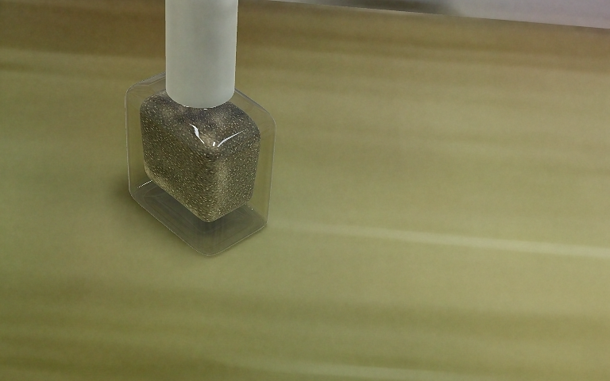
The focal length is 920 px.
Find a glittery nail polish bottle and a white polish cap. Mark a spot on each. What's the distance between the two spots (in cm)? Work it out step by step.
Glittery nail polish bottle: at (221, 172), depth ≈ 21.2 cm
White polish cap: at (188, 60), depth ≈ 20.5 cm
Offset in the image plane ≈ 2.6 cm
Depth offset = 21.2 − 20.5 = 0.7 cm
Straight-line distance = √(offset in the image plane² + depth offset²) = √(2.6² + 0.7²) = 2.7 cm
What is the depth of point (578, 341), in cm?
21.8
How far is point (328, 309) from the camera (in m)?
0.219
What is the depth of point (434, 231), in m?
0.244
